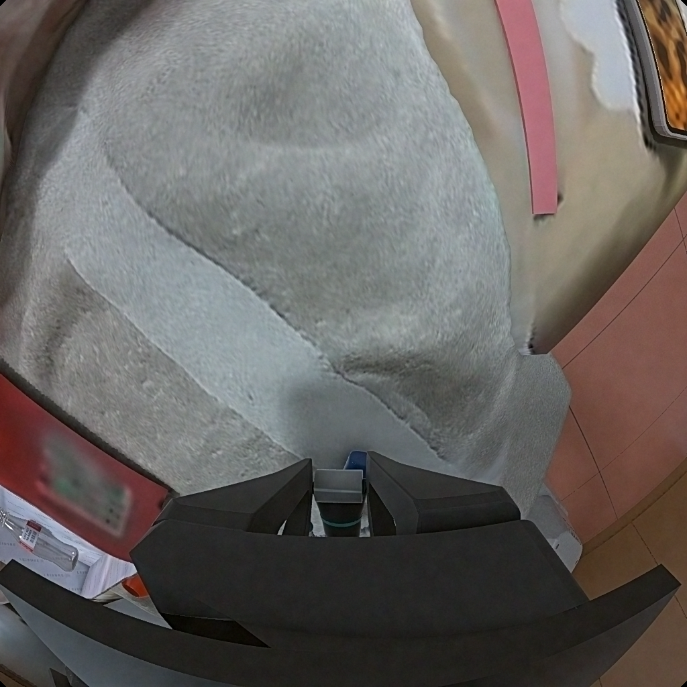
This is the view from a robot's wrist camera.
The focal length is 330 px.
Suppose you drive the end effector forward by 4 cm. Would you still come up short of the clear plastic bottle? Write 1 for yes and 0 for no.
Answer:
0
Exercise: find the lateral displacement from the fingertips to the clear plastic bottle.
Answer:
31 cm left
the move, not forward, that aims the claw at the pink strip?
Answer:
9 cm right and 15 cm up
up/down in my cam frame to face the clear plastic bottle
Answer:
down
